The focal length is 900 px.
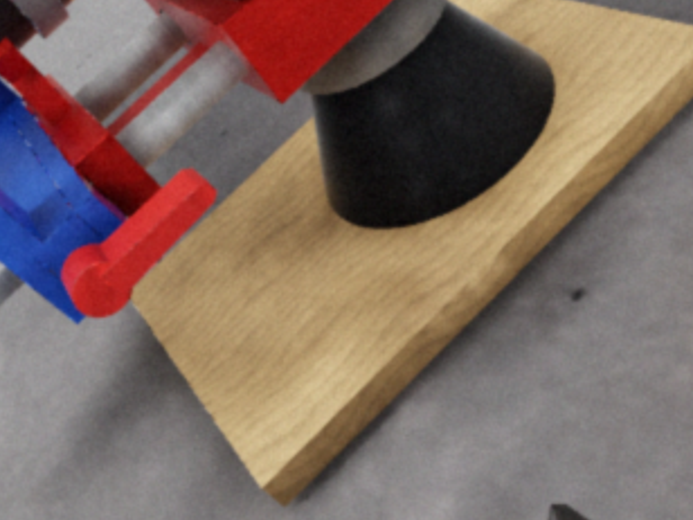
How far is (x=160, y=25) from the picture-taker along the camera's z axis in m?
0.276

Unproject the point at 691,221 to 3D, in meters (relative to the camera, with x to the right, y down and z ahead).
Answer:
(0.094, -0.011, 0.251)

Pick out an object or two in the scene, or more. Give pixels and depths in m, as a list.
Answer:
- rod (154, 39): 0.275 m

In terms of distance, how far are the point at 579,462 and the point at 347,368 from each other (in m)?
0.072

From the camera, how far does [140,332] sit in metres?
0.359

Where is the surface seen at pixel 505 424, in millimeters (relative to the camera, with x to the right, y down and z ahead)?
(41, 43, 242)

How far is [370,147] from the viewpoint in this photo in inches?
11.19

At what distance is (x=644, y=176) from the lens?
0.888 ft

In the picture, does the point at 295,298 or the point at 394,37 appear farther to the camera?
the point at 295,298

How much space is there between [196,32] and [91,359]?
16.3 centimetres

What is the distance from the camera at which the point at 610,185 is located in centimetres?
27.5

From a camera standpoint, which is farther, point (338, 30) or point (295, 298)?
point (295, 298)

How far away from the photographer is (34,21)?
218mm

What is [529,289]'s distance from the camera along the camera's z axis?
0.266 metres

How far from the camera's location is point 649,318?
0.239 m

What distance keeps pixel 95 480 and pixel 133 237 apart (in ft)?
0.481

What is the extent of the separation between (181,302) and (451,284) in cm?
11.4
